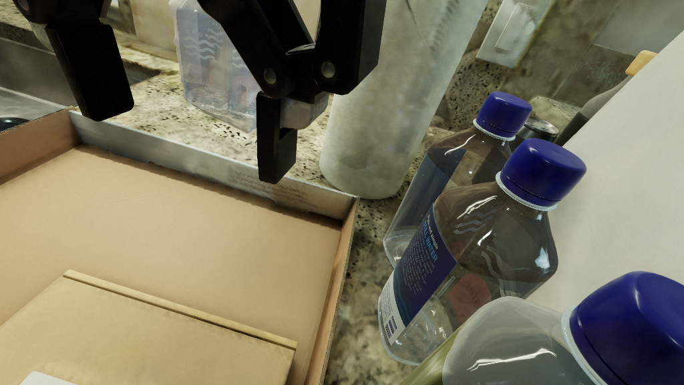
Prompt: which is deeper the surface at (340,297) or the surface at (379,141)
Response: The surface at (379,141), by depth.

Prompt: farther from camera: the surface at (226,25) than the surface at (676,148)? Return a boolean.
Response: false

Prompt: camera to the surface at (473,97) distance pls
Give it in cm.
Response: Somewhere near 56.4 cm.

